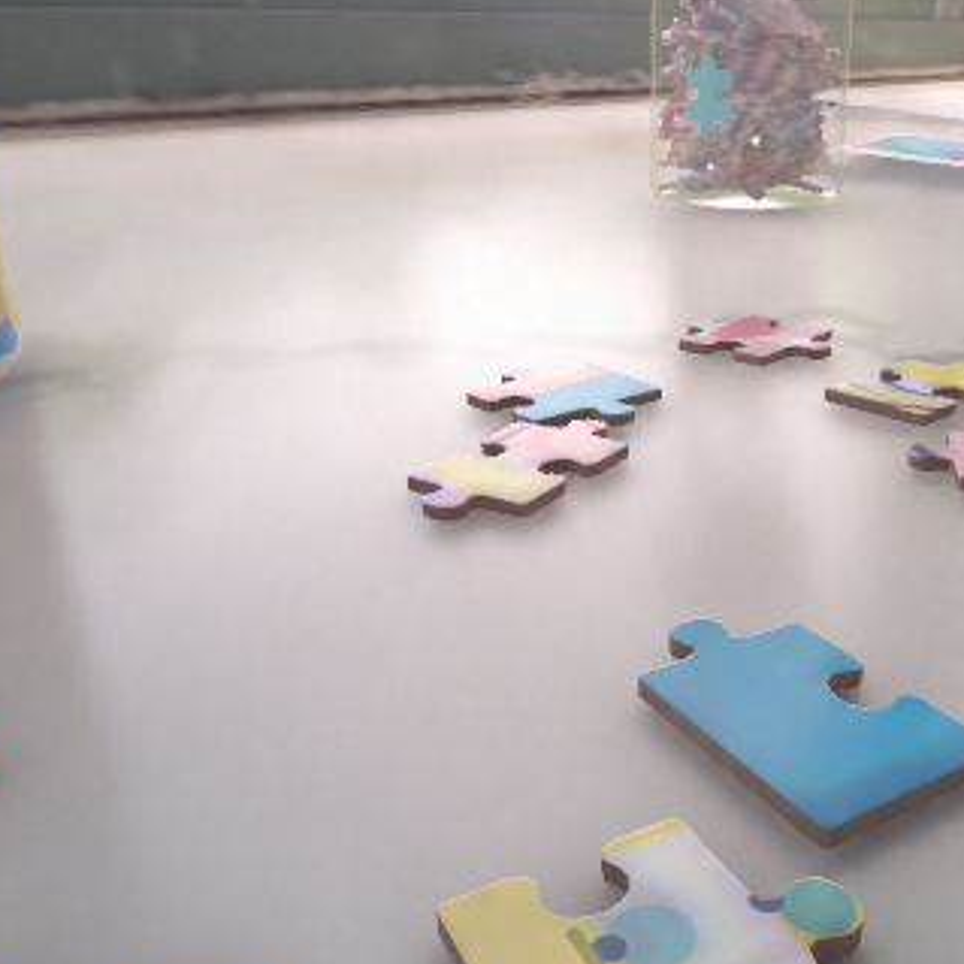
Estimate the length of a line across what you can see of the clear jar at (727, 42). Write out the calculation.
Physical size: about 5.1 cm
Edge pixels: (652, 42), (851, 44)
Size in pixels = sqrt((851 - 652)^2 + (44 - 42)^2) = 199 px
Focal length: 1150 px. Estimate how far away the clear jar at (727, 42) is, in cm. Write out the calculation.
Depth = focal length * physical size / size in pixels = 1150 * 5.1 / 199 = 29.5 cm
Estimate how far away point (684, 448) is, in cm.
13.1
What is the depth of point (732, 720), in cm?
7.6
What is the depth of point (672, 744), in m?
0.08
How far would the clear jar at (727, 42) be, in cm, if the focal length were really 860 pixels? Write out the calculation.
Depth = focal length * physical size / size in pixels = 860 * 5.1 / 199 = 22.0 cm
